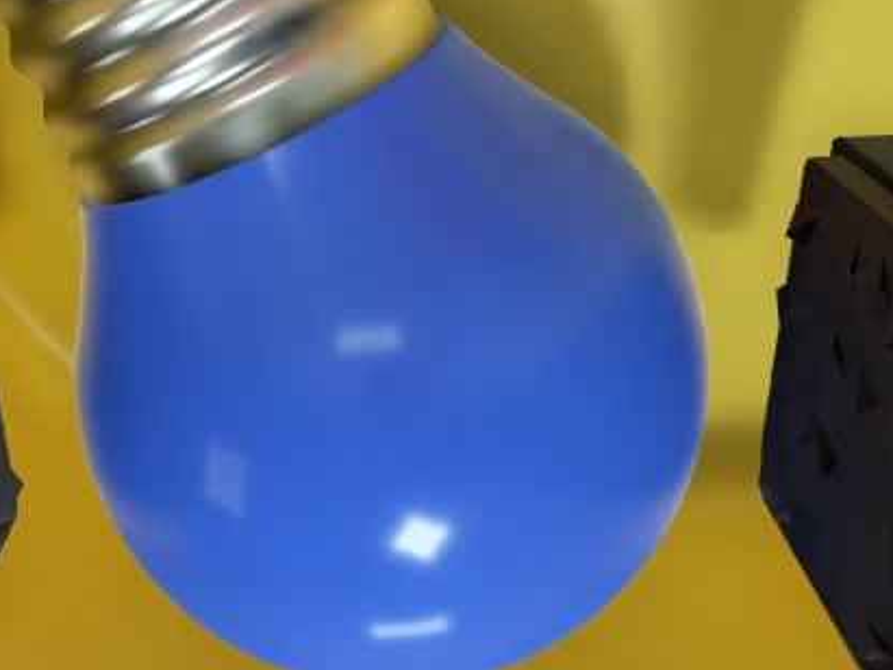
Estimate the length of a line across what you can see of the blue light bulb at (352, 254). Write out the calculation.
Actual span ≈ 3.6 cm
Opposite edges: (76, 331), (640, 174)
Apparent span = √((640 − 76)² + (331 − 174)²) = 585 px
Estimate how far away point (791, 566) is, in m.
0.116
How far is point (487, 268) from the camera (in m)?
0.067
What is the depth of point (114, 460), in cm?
7.5
